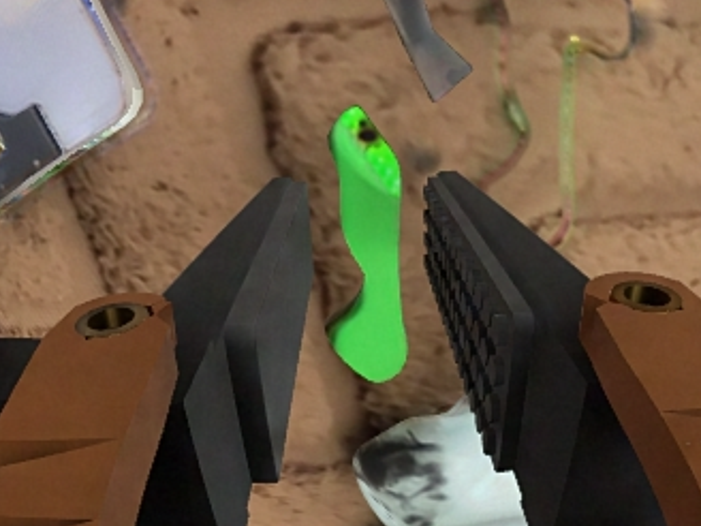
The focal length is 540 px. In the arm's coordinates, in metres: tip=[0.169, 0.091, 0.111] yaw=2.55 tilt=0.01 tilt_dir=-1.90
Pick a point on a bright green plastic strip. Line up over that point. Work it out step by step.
Bright green plastic strip: at (357, 157)
Going straight down, the gripper lands at: (365, 213)
Error right in the picture ≈ -0.002 m
Error up in the picture ≈ 0.013 m
Picture right, in the arm's axes = (cos(yaw), sin(yaw)) = (cos(2.55), sin(2.55)) = (-0.830, 0.558)
Picture up, in the arm's axes = (-sin(yaw), cos(yaw)) = (-0.558, -0.830)
Move = error right · picture right + error up · picture up = -0.002 · (-0.830, 0.558) + 0.013 · (-0.558, -0.830) = (-0.006, -0.012) m
Target = tip + move = (0.169, 0.091) + (-0.006, -0.012) = (0.163, 0.079) m
Length of the move = √((-0.006)² + (-0.012)²) = 0.013 m
Lined up already (within 0.02 m)? 0.013 < 0.02, so yes
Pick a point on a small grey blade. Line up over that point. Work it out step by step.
Small grey blade: at (447, 73)
Going straight down, the gripper lands at: (365, 213)
Error right in the picture ≈ 0.019 m
Error up in the picture ≈ 0.031 m
Picture right, in the arm's axes = (cos(yaw), sin(yaw)) = (cos(2.55), sin(2.55)) = (-0.830, 0.558)
Picture up, in the arm's axes = (-sin(yaw), cos(yaw)) = (-0.558, -0.830)
Move = error right · picture right + error up · picture up = 0.019 · (-0.830, 0.558) + 0.031 · (-0.558, -0.830) = (-0.033, -0.015) m
Target = tip + move = (0.169, 0.091) + (-0.033, -0.015) = (0.136, 0.076) m
Length of the move = √((-0.033)² + (-0.015)²) = 0.036 m
Lined up already (within 0.02 m)? 0.036 ≥ 0.02, so no
